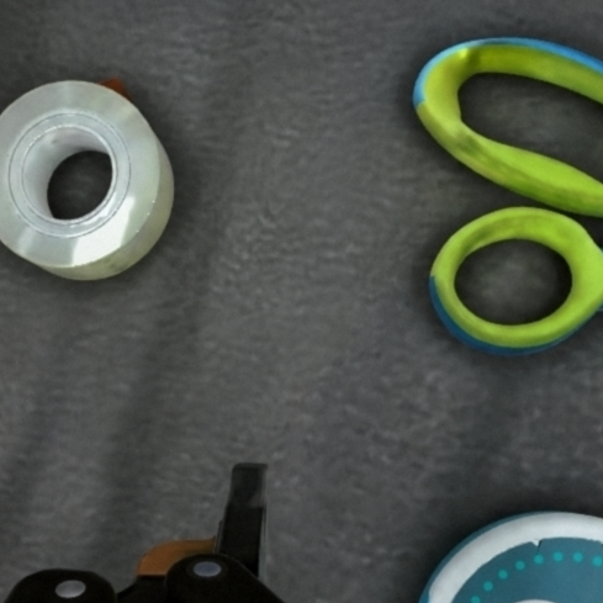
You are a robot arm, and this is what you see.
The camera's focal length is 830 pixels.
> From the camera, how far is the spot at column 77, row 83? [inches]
9.4 in
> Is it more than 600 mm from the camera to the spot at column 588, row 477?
no
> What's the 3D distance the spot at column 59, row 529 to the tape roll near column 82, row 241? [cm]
8.5 cm
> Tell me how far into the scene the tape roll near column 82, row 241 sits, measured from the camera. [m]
0.232 m
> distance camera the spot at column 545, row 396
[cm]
23.9 cm
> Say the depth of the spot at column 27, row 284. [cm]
25.1 cm
